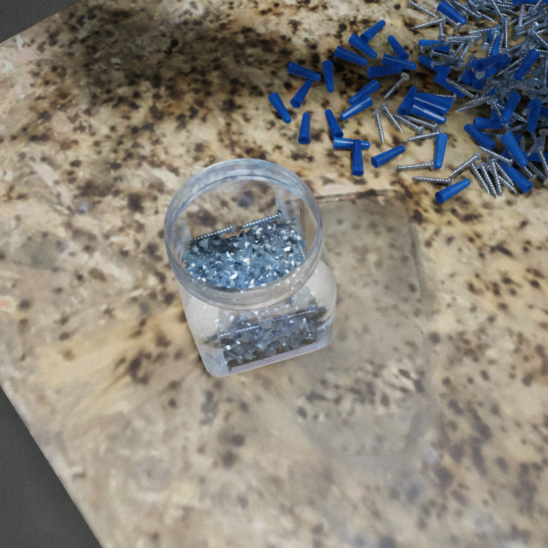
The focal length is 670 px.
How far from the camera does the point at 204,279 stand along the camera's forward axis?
414 millimetres

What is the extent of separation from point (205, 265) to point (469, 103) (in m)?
0.26

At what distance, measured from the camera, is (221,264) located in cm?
41.7

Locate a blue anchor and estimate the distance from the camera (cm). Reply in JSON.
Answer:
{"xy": [530, 57], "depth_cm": 52.4}

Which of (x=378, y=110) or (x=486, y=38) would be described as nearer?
(x=378, y=110)

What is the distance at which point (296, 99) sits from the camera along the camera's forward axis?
53.0 centimetres

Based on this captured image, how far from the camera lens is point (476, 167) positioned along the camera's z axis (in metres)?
0.49

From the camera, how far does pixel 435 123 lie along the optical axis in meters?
0.51

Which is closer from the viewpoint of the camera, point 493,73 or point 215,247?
point 215,247

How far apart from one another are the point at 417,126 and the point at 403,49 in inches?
3.14

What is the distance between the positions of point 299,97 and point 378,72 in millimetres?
69

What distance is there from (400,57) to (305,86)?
0.08m

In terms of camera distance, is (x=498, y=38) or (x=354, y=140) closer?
(x=354, y=140)

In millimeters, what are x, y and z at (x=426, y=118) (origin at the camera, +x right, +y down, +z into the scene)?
(119, -121, 524)

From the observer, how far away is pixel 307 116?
1.725 ft

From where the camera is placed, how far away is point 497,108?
0.50 m

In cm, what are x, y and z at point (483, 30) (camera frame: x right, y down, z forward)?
(17.4, -20.3, 55.8)

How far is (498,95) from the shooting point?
1.677ft
